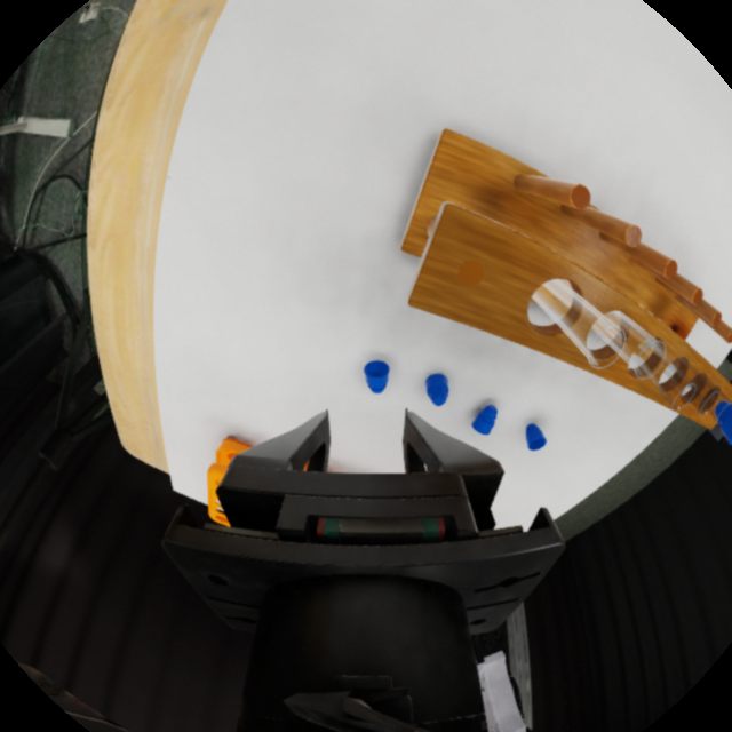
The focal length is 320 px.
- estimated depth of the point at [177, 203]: 0.152 m
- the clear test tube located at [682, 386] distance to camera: 0.077 m
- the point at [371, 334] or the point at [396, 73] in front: the point at [396, 73]
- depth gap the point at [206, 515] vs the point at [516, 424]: 0.856 m
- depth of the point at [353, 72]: 0.108 m
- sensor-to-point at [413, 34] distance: 0.093 m
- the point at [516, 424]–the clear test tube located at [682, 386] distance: 0.166 m
